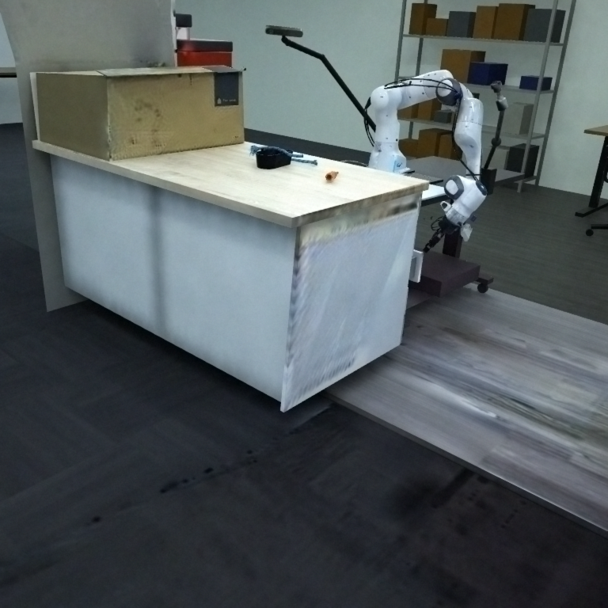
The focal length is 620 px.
1. What's the distance to the black bin at 265,156 from the camera position?
A) 1.64 metres
B) 2.50 metres
B) 2.50 metres
2. What is the distance between the camera and the brown cardboard box at 180,123?
A) 0.65 metres
B) 1.05 metres
C) 1.69 metres
D) 2.72 metres
D) 2.72 metres
3. How far does the point at 324,595 lie from the point of view of this shot?
A) 1.68 metres
B) 0.79 metres
A) 1.68 metres
4. Depth of the point at 146,4 from the viewer?
A) 3.07 metres
B) 1.46 metres
A) 3.07 metres
5. The point at 442,607 closer than 0.85 metres to the lens?
A) Yes
B) No
B) No
6. How far off is the point at 590,312 from whoever took this picture?
A) 7.00 metres
B) 3.52 metres
C) 2.50 metres
D) 4.97 metres
B) 3.52 metres
